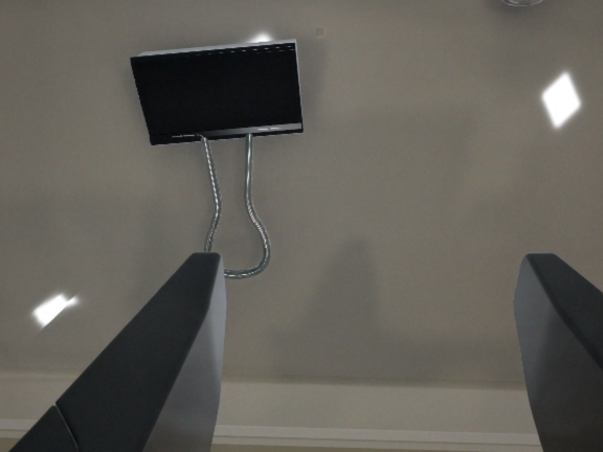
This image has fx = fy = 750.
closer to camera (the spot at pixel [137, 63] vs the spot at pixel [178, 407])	spot at pixel [178, 407]
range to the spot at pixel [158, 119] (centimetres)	15.3
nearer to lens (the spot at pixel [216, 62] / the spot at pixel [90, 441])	spot at pixel [90, 441]
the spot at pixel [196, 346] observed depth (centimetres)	8.6
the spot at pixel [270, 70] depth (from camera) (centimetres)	14.6
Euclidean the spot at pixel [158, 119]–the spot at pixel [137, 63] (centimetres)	1.3
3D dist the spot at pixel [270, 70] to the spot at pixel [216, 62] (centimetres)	1.1
